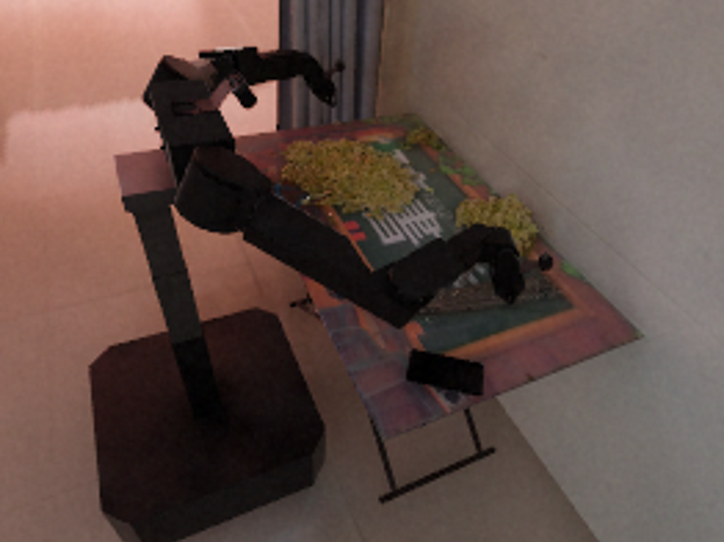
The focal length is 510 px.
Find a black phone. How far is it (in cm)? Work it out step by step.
Location: (429, 369)
Edge pixels: (407, 365), (483, 380)
Size in the image = sqrt((483 - 407)**2 + (380 - 365)**2) = 77 px
Physical size ~ 16.2 cm
Depth = focal length * physical size / size in the image = 510 * 16.2 / 77 = 107.3 cm
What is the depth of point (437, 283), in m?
0.908
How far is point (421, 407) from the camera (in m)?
1.034
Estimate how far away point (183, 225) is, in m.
2.512
